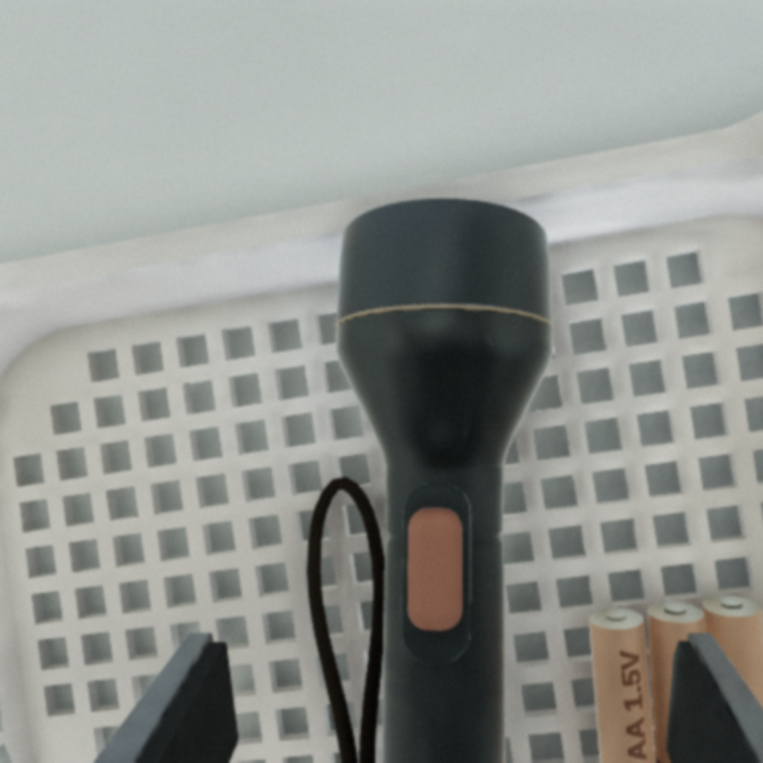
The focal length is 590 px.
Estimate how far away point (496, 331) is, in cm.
11.7
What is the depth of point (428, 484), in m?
0.12
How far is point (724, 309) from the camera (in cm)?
16.0
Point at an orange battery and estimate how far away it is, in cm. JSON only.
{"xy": [627, 716], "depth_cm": 14.8}
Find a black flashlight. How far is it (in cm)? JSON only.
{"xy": [433, 409], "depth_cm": 12.0}
